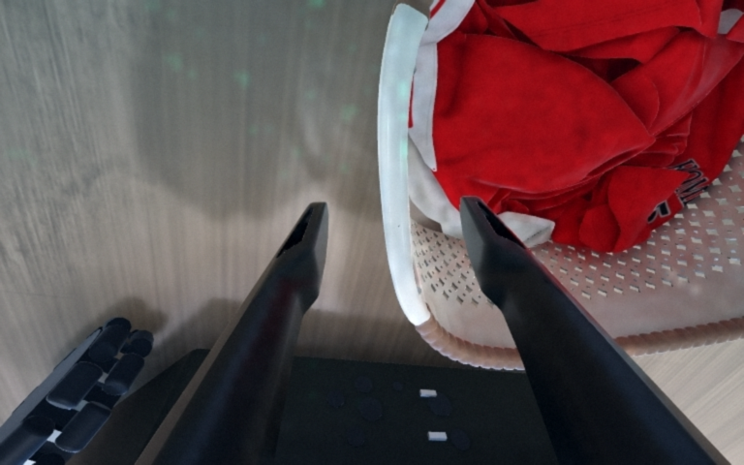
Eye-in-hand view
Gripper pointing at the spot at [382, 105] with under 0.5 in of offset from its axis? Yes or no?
no
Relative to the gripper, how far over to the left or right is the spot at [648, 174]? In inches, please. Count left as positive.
-7.6
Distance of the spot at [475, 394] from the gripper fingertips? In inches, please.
11.9
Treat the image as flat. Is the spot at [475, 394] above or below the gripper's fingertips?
below
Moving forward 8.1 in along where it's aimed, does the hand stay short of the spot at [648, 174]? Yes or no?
no
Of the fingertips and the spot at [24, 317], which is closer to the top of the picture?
the fingertips
